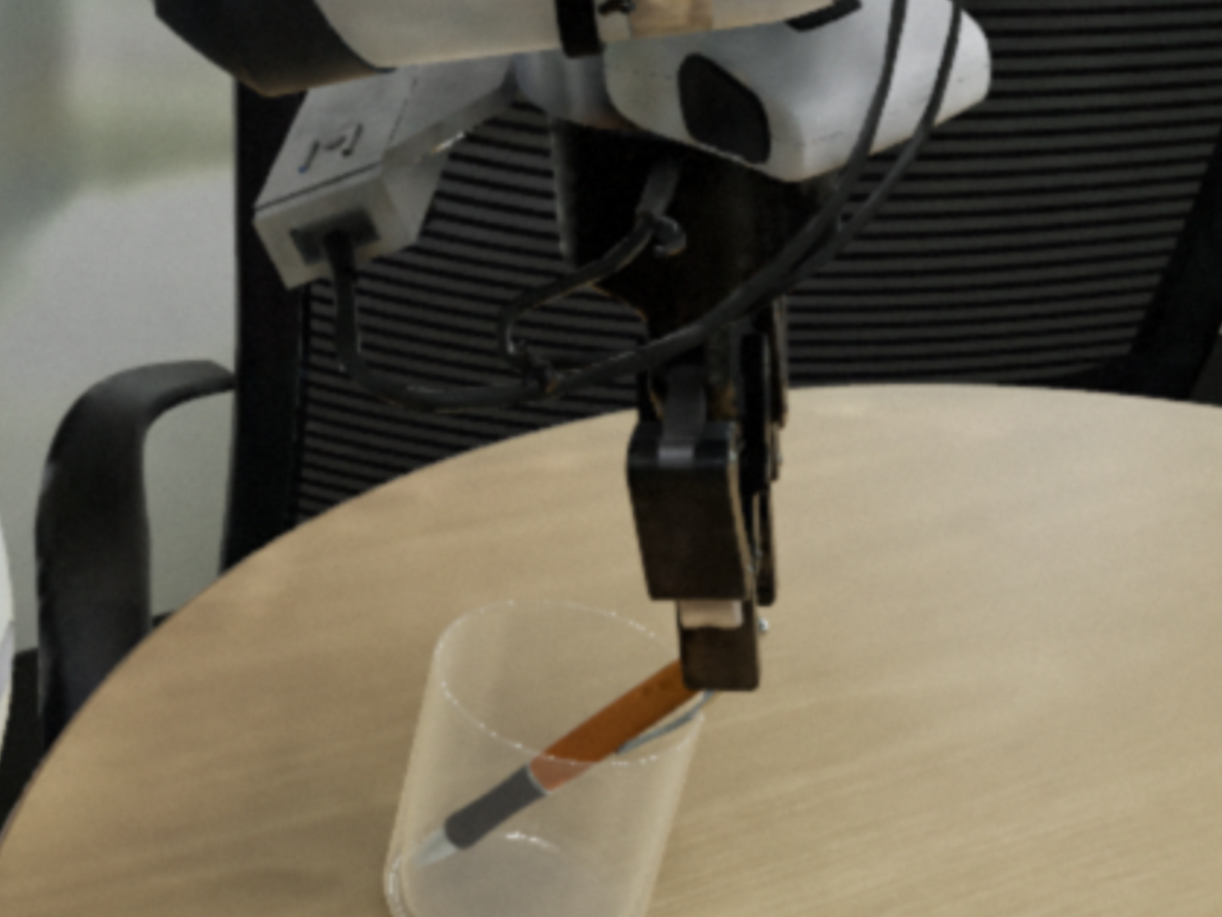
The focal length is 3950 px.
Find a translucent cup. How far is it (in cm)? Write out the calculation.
Location: (479, 783)
Edge pixels: (407, 765), (670, 825)
Apparent size = sqrt((670 - 407)^2 + (825 - 765)^2) = 270 px
True size ≈ 7.9 cm
Distance from the camera = focal length * true size / apparent size = 3950 * 7.9 / 270 = 115.6 cm
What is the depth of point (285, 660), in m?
1.295
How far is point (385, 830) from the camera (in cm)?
123.3
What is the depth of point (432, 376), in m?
1.641
